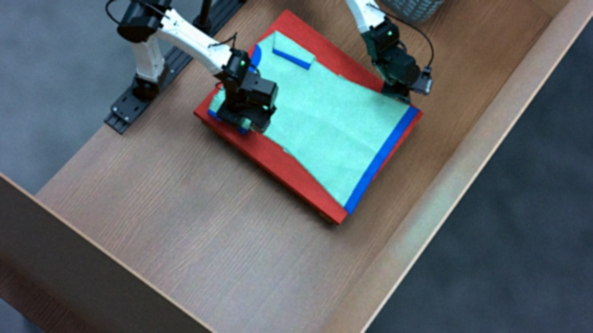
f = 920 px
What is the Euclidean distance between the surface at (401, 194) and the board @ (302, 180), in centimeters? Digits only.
31
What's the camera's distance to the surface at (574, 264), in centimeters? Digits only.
337
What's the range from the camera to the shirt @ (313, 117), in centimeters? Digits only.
245
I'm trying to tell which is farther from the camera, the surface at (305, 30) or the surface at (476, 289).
surface at (476, 289)
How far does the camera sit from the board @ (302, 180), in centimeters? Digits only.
238
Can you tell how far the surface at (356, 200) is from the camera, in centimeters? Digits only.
239
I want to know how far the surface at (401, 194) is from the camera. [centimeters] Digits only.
252
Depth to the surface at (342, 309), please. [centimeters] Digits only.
222
